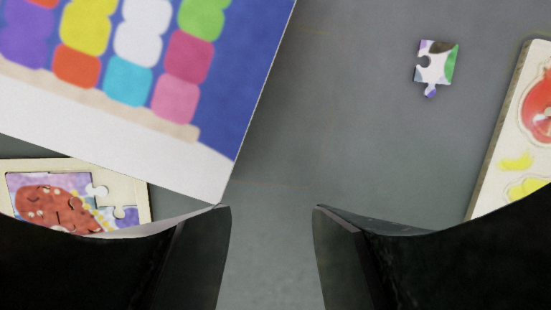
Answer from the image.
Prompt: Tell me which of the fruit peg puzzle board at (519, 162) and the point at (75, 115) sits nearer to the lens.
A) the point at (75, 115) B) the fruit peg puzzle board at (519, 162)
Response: A)

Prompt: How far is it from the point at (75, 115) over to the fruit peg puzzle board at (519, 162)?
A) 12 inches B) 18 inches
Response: A)

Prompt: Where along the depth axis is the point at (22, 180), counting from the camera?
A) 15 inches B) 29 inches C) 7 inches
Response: C)

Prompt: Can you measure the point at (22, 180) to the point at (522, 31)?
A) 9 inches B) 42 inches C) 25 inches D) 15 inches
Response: D)

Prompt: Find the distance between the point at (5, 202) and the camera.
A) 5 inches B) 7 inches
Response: B)

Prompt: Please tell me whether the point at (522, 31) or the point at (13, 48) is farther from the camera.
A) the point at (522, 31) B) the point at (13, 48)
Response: A)

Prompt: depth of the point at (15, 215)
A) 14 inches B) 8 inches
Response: B)

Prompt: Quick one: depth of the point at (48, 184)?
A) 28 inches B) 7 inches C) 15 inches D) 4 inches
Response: B)

